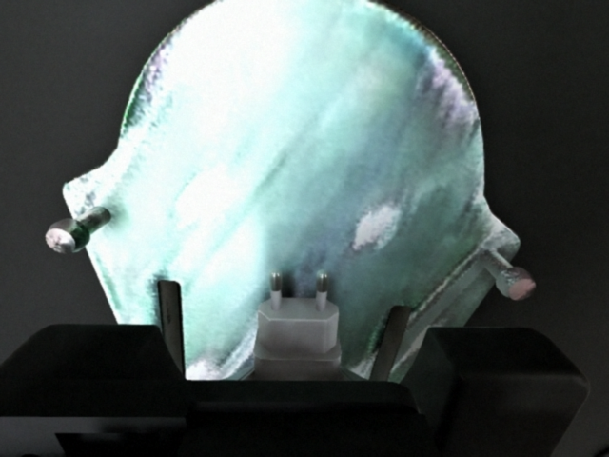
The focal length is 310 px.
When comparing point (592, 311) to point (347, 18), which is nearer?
point (347, 18)

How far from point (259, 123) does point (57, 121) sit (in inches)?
3.56

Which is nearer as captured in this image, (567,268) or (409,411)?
(409,411)

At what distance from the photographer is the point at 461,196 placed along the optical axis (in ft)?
0.397

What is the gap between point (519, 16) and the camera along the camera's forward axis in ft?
0.371

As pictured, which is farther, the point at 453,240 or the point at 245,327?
the point at 245,327

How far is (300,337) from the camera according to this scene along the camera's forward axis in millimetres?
128

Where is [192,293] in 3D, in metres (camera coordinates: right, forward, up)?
(-0.051, 0.142, -0.030)

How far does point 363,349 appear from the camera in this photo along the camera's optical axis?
0.157m

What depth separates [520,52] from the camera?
0.118 metres

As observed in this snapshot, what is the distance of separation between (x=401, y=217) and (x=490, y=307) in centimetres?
9.3

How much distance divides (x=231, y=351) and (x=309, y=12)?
0.149 meters

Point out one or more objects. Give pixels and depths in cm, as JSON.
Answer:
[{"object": "white charger", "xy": [298, 348], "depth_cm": 13.1}]

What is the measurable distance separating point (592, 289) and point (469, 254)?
0.306ft

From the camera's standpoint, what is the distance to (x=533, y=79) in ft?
0.401

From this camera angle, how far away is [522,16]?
11.3 centimetres

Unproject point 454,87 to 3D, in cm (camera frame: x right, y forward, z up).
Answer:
(5.1, 10.4, 4.8)

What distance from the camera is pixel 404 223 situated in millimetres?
126
